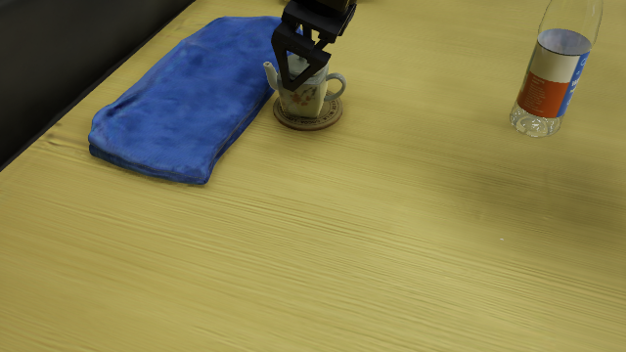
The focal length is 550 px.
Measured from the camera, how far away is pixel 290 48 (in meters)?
0.609

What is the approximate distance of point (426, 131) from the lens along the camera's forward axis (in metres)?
0.724

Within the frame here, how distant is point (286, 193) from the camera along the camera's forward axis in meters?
0.645

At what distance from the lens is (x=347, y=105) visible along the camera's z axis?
76.8 cm

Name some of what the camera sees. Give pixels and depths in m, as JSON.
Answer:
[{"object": "blue towel", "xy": [206, 64], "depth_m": 0.789}, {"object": "clear water bottle", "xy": [562, 25], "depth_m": 0.609}]

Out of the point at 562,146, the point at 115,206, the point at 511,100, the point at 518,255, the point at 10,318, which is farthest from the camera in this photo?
the point at 511,100

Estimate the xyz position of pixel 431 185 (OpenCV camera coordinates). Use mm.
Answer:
(140, 11, 652)

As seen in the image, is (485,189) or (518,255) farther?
(485,189)

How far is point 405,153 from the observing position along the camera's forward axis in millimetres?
694

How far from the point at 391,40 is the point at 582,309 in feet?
1.702

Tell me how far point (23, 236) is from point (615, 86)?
79.7 cm

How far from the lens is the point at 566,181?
65.5cm

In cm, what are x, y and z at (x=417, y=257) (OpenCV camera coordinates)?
(10.8, 8.5, 57.5)

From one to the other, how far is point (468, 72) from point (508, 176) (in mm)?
223

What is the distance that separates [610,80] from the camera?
805 millimetres

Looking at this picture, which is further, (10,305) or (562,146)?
(562,146)

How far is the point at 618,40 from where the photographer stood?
0.886 metres

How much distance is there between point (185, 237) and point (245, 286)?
0.096 meters
